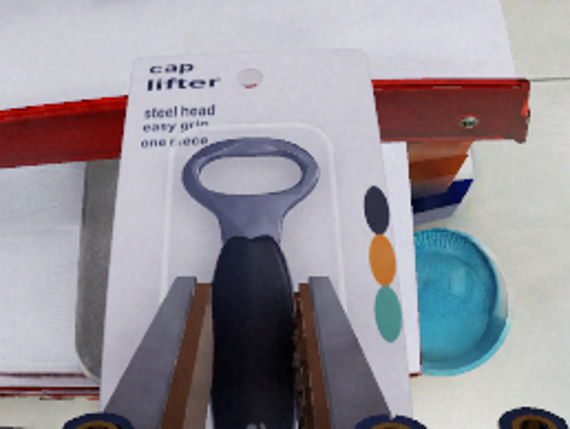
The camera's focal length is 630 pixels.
> Give me the range from the camera to point (151, 151). Reply in plain English.
Depth: 165 millimeters.
> Give me the range from the camera to point (555, 392). Reply in plain English.
Depth: 1116 millimeters.
> Give me the range from the camera to point (524, 166). Reply in plain English.
Depth: 1255 millimeters.
> Give me the range from the camera to point (266, 242). Reply in plain English.
Depth: 145 millimeters.
> Give me the range from the camera to point (489, 290). Reply in plain English.
Depth: 1116 millimeters.
> Give me the range from the camera to point (279, 213). Reply in plain English.
Depth: 151 millimeters.
> What's the camera depth reading for point (268, 308)? Reply in plain English.
It's 137 millimeters away.
